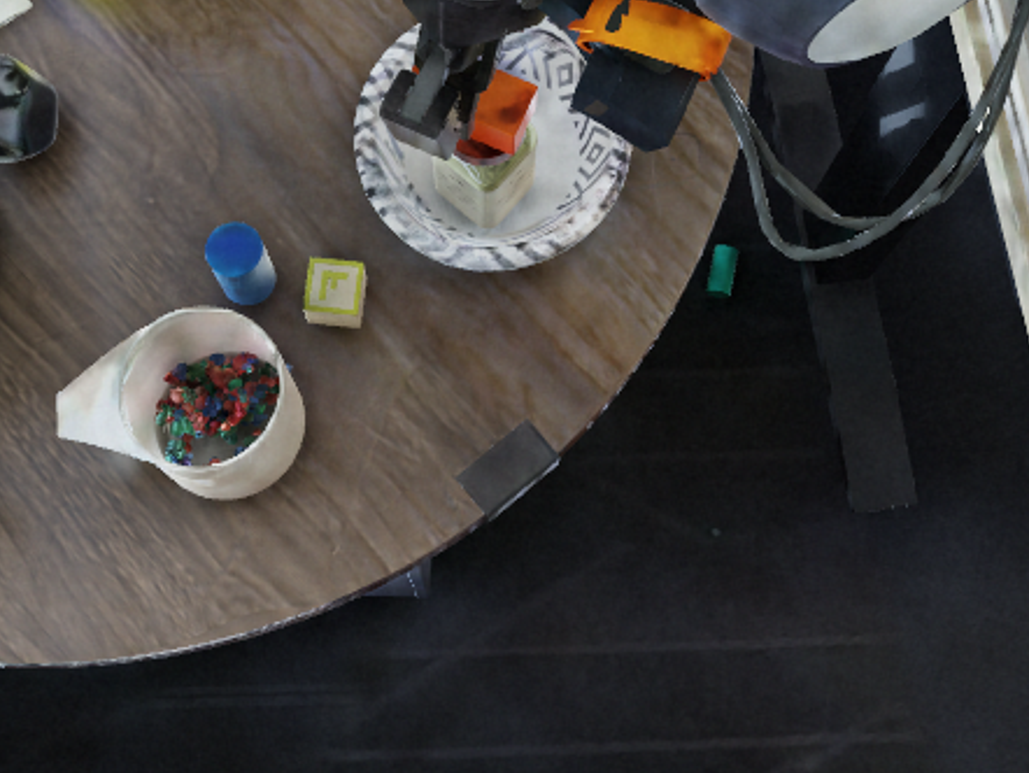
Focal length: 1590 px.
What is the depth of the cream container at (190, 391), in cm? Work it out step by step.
Actual size ≈ 8.0 cm
Endpoints: (159, 467), (225, 309)
Size in pixels = √((225 − 159)² + (467 − 309)²) = 171 px
Depth = focal length × actual size / size in pixels = 1590 × 8.0 / 171 = 74.4 cm
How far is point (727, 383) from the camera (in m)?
1.914
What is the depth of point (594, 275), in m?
0.883
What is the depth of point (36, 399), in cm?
84.1
